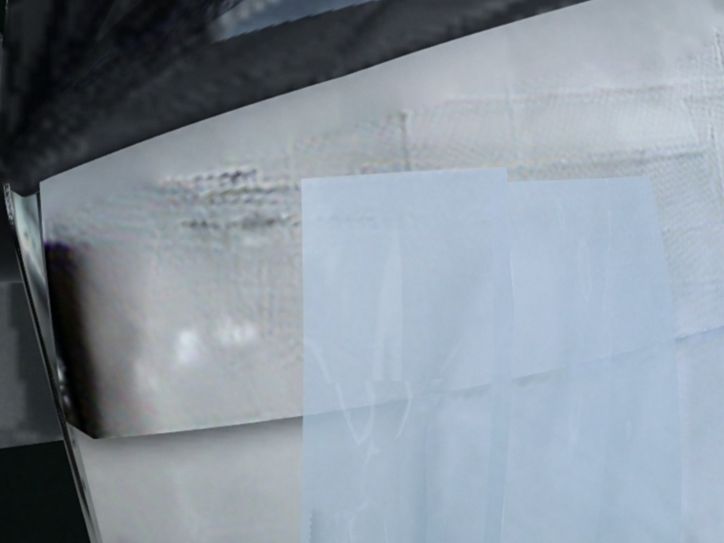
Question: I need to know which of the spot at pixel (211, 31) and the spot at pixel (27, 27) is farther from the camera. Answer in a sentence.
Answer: The spot at pixel (27, 27) is deeper.

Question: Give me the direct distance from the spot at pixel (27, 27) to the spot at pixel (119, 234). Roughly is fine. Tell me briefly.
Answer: Straight line: 7 cm.

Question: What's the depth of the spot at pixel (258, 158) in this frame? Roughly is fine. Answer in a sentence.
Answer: The depth is 18 cm.

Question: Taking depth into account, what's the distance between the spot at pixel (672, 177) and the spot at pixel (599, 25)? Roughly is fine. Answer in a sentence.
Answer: It's about 6 cm.

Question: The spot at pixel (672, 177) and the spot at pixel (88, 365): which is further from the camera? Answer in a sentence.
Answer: The more distant is the spot at pixel (672, 177).

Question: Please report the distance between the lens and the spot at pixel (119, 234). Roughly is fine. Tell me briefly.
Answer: Estimated at 17 cm.

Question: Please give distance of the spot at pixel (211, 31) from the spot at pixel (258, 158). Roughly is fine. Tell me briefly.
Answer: Looks like 6 cm.

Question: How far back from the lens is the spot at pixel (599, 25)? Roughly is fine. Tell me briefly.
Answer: Around 20 cm.

